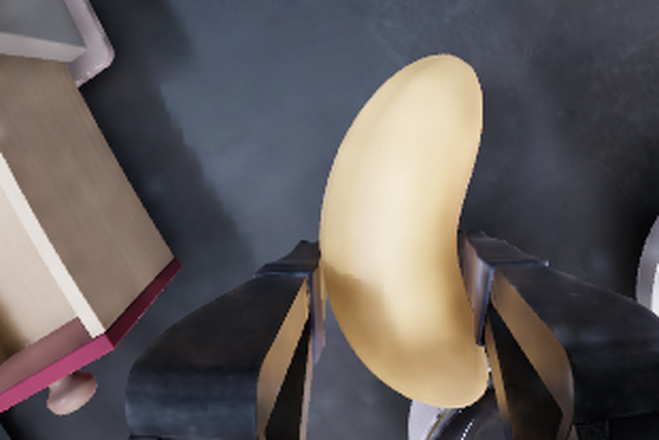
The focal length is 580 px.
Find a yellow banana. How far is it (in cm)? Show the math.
Pixel: (400, 134)
Edges: (398, 72), (406, 397)
Span in the image = √((406 - 398)² + (397 - 72)²) = 325 px
Actual span ≈ 7.8 cm
Depth = focal length · actual span / span in the image = 580 · 7.8 / 325 = 13.9 cm
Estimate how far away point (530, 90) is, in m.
0.254
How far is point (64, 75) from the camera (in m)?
0.217
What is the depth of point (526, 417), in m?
0.108
